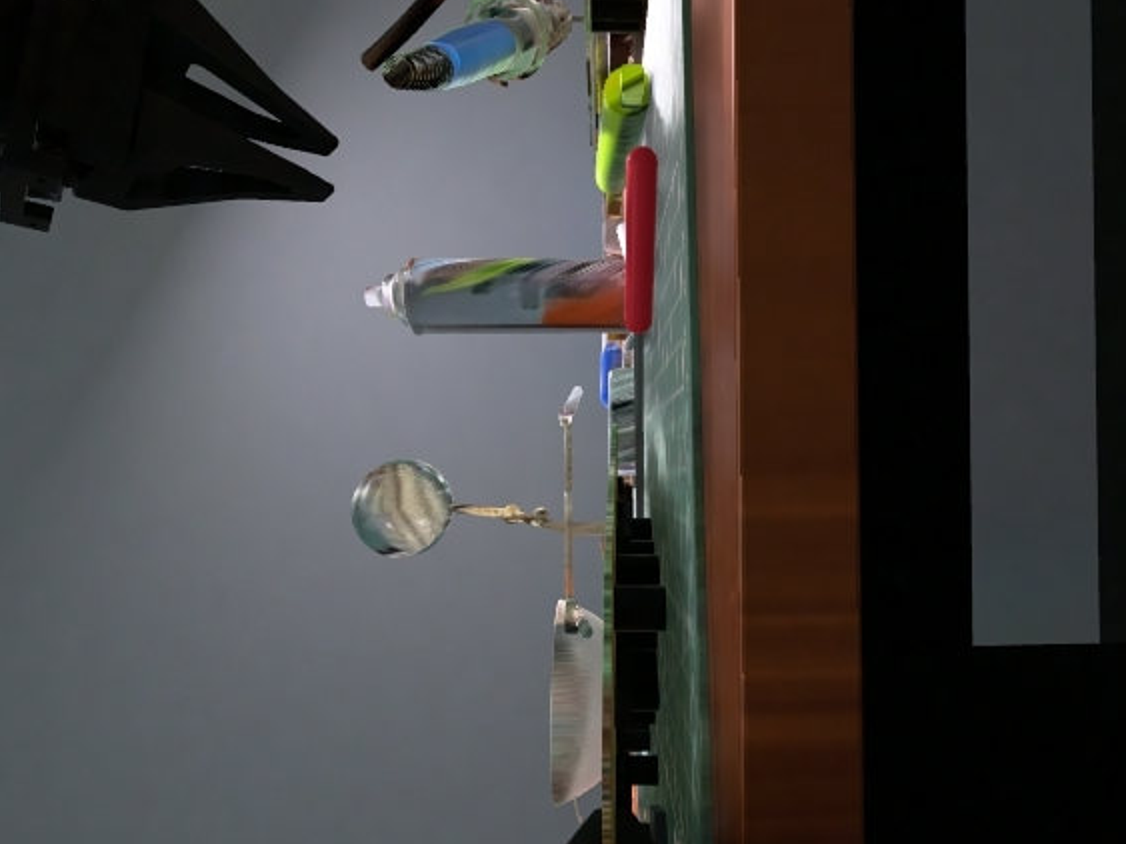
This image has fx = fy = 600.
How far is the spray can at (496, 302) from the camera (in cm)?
36.0
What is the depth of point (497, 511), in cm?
36.8
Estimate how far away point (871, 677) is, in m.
0.630
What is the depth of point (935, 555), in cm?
68.3
